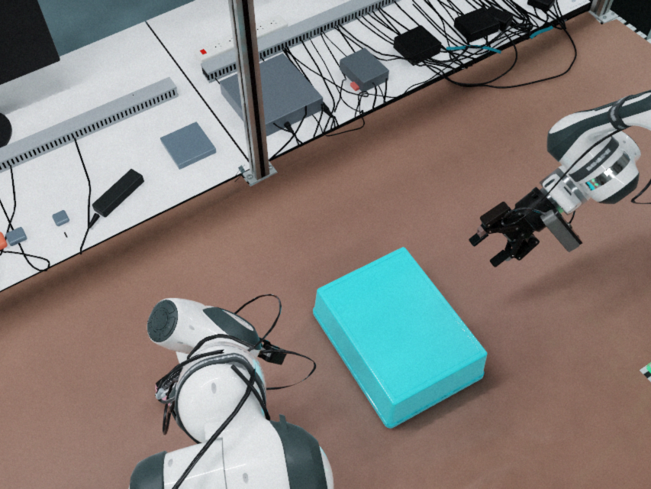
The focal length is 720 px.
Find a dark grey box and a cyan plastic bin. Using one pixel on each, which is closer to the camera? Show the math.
Dark grey box: at (278, 74), depth ≈ 205.8 cm
Cyan plastic bin: at (395, 339), depth ≈ 149.5 cm
Depths: 149.5 < 205.8
Closer: cyan plastic bin
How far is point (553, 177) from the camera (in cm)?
142.3
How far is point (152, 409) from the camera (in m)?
1.55
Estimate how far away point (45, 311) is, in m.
1.71
